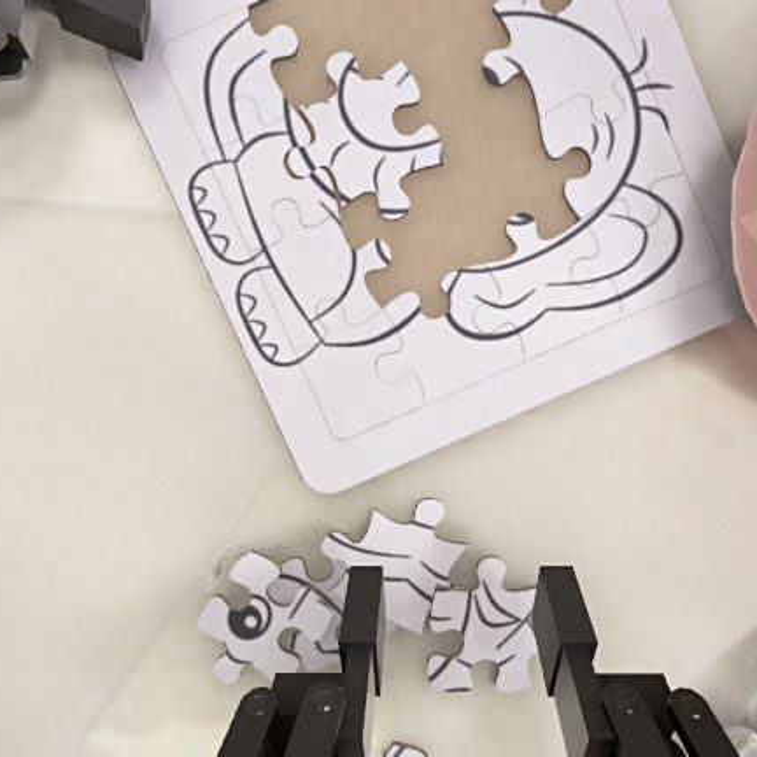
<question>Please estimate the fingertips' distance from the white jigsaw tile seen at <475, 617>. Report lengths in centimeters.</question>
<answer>about 3.0 cm</answer>
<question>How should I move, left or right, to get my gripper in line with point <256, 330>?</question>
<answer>left</answer>
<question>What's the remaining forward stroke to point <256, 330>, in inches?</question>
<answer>about 1.8 in</answer>
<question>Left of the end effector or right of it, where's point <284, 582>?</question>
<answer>left</answer>
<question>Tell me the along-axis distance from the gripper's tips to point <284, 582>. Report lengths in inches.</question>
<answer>about 0.7 in</answer>
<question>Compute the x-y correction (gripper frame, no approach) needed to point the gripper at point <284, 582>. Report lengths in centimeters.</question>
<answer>4.6 cm left, then 1.9 cm down</answer>
